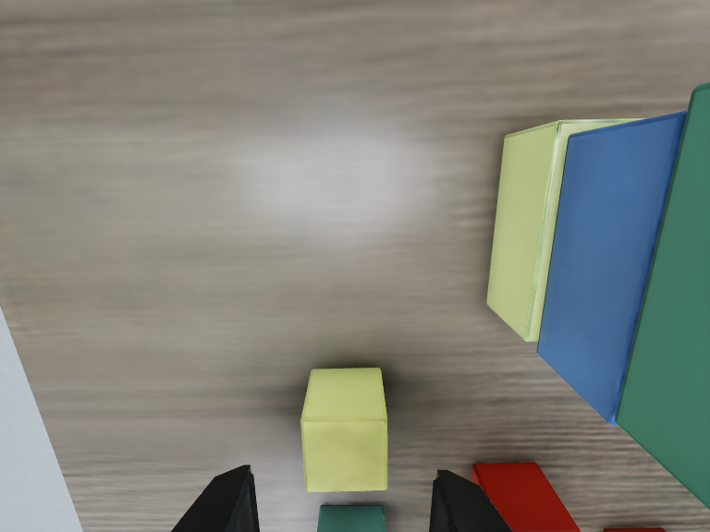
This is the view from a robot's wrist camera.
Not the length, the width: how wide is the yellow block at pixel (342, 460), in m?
0.027 m
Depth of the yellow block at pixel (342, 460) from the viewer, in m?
0.103 m
